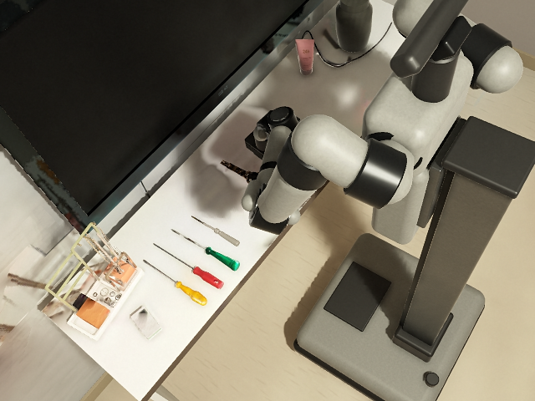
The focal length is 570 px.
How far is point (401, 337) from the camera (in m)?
1.73
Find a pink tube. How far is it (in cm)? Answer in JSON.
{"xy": [301, 44], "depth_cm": 158.7}
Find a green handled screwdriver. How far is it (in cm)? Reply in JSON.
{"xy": [233, 266], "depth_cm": 137.7}
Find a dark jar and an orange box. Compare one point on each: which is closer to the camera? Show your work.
Dark jar: at (360, 22), depth ≈ 158.2 cm
Orange box: at (99, 312), depth ≈ 133.1 cm
Depths: 133.1 < 158.2
Closer: orange box
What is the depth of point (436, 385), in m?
1.74
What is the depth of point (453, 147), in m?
0.93
